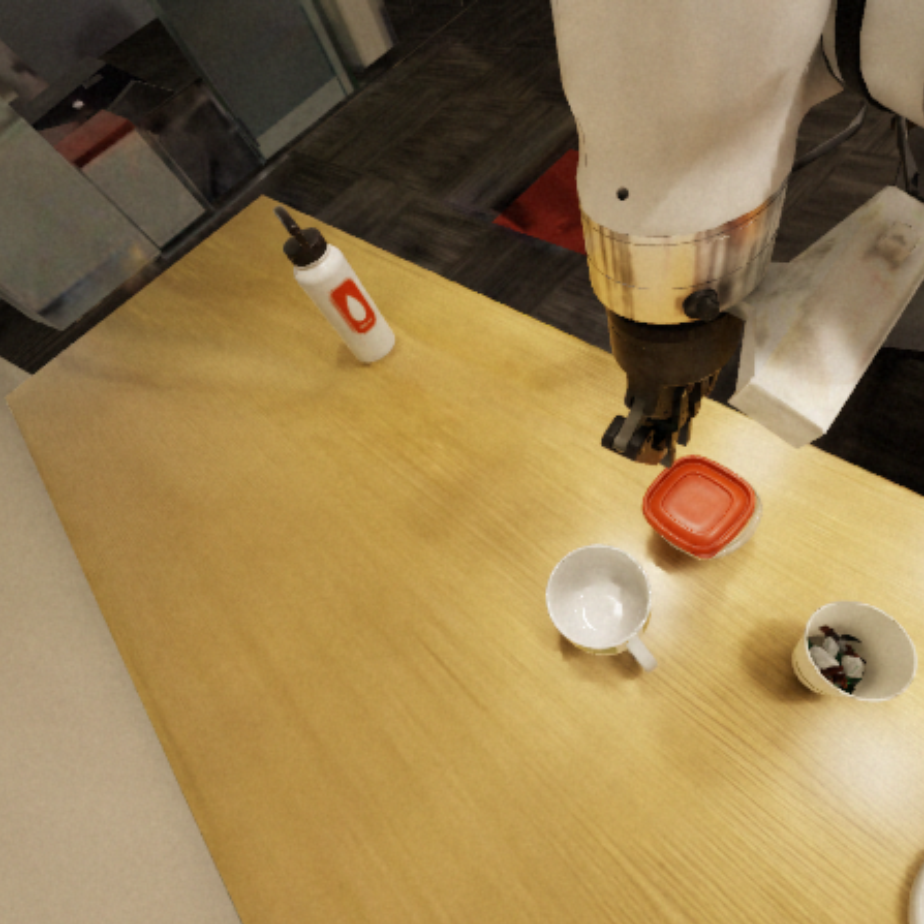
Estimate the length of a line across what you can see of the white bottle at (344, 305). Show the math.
Physical span ≈ 20.7 cm
Opposite edges: (316, 262), (380, 359)
Apparent span = √((380 - 316)² + (359 - 262)²) = 116 px
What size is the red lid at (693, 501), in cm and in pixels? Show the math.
Physical span ≈ 11.3 cm
Opposite edges: (657, 477), (739, 532)
Apparent span = √((739 - 657)² + (532 - 477)²) = 99 px
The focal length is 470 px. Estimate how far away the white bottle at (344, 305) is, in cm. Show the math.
Depth = focal length · physical span / apparent span = 470 · 20.7 / 116 = 83.9 cm
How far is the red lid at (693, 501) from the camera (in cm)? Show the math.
Depth = focal length · physical span / apparent span = 470 · 11.3 / 99 = 53.6 cm
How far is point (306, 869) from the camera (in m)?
0.56
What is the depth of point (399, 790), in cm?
57.2
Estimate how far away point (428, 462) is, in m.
0.80
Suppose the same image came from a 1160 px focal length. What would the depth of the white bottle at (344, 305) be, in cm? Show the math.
Depth = focal length · physical span / apparent span = 1160 · 20.7 / 116 = 207.0 cm
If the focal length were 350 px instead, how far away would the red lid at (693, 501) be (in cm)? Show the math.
Depth = focal length · physical span / apparent span = 350 · 11.3 / 99 = 39.9 cm
